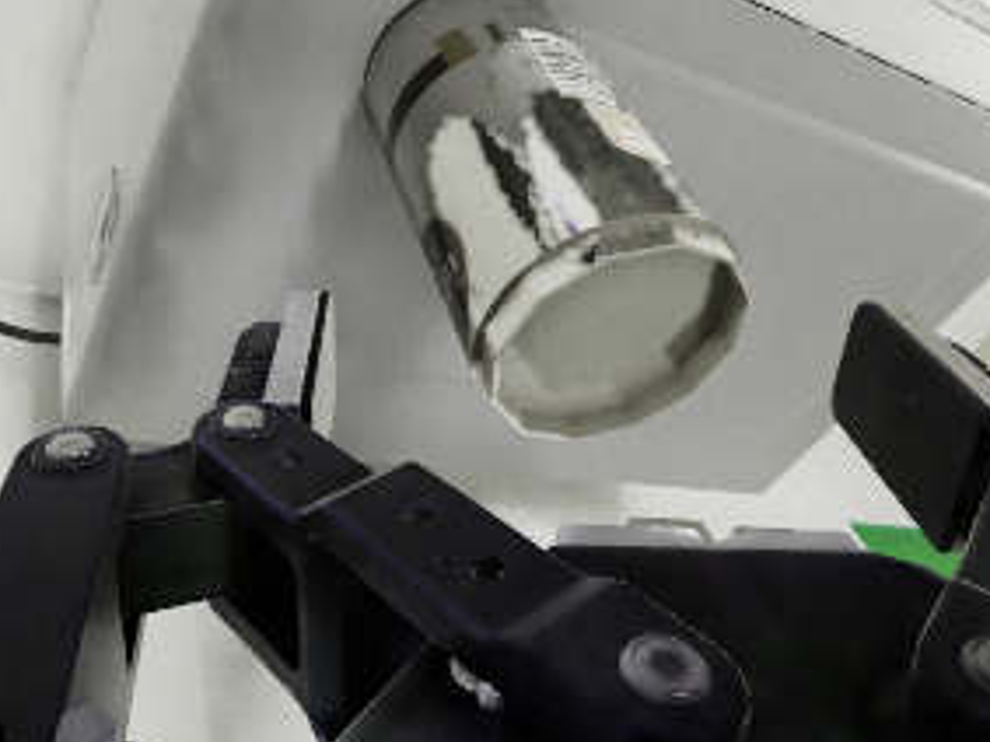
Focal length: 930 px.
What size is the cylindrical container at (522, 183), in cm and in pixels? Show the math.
Real span ≈ 14.5 cm
Edge pixels: (384, 28), (676, 405)
Span in the image = √((676 − 384)² + (405 − 28)²) = 477 px
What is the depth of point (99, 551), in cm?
8.7
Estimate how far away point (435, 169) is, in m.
0.251
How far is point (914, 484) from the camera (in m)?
0.134
